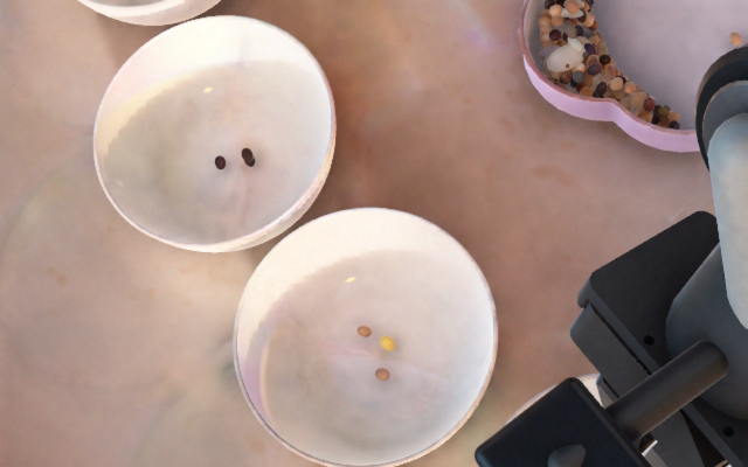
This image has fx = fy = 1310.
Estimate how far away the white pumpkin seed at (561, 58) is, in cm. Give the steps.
Real size ≈ 2.0 cm
Edges: (546, 65), (585, 50)
Size in pixels = √((585 − 546)² + (65 − 50)²) = 42 px
Depth = focal length × real size ÷ size in pixels = 1310 × 2.0 ÷ 42 = 62.4 cm
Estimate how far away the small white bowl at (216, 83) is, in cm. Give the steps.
Real size ≈ 11.7 cm
Edges: (93, 133), (335, 133)
Size in pixels = 335 − 93 = 242 px
Depth = focal length × real size ÷ size in pixels = 1310 × 11.7 ÷ 242 = 63.3 cm
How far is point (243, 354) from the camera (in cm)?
59.1
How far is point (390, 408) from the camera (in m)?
0.618
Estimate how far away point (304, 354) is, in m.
0.629
